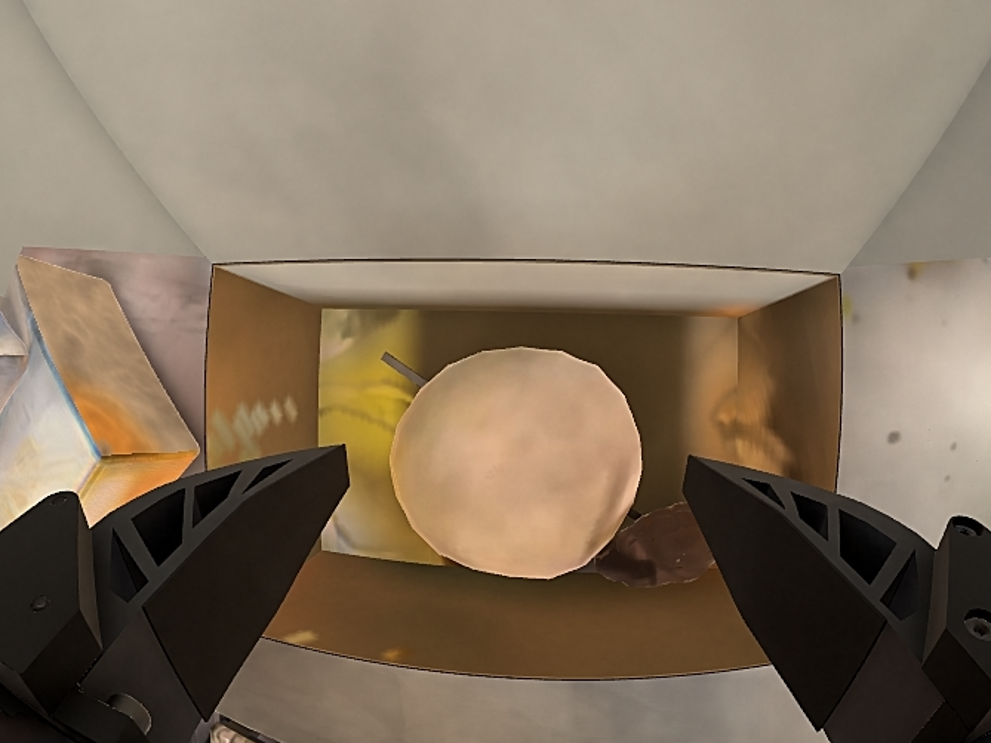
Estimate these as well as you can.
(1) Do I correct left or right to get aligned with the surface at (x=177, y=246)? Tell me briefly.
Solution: I'm going with left.
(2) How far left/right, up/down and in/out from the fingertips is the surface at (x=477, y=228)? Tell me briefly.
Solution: The move is 0.8cm left, 6.2cm up and 0.7cm forward.
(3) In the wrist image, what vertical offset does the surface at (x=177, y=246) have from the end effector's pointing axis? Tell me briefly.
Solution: Offset is 6.1cm up.
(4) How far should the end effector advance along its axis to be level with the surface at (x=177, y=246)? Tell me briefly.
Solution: Around 0.9cm forward.
